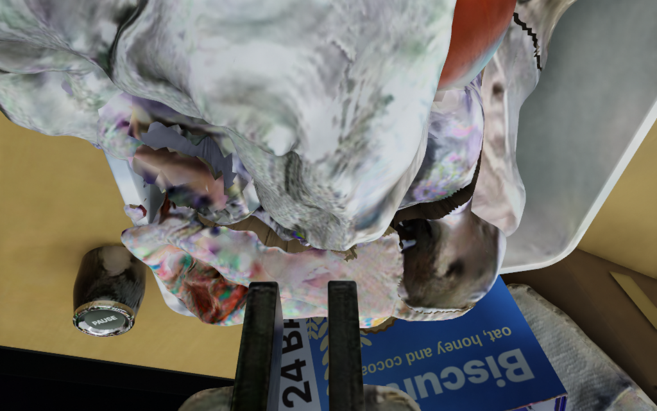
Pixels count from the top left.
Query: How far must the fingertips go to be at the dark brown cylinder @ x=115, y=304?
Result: 37.4cm
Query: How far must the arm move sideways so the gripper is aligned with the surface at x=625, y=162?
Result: right by 18.7cm
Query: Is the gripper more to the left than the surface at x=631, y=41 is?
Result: yes
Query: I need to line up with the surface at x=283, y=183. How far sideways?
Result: left by 0.9cm
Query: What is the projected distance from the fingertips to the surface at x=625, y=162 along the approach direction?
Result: 14.8cm
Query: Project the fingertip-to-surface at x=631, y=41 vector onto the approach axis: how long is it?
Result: 18.0cm
